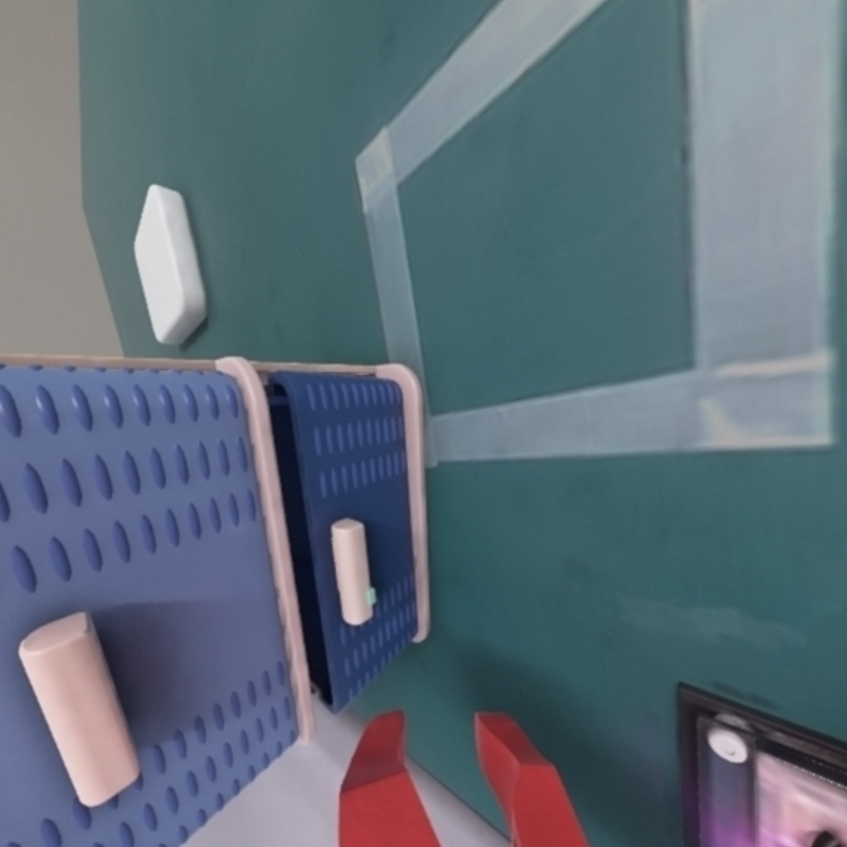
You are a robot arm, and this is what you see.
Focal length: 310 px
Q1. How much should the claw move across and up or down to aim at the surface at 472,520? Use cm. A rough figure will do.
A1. 2 cm right, 5 cm up.

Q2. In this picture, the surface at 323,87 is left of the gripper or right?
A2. Left.

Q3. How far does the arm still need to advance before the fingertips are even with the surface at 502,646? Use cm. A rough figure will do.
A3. 4 cm.

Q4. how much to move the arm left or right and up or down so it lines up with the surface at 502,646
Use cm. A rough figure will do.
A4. 3 cm right, 0 cm up.

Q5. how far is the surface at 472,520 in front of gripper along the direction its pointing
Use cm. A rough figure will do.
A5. 3 cm.

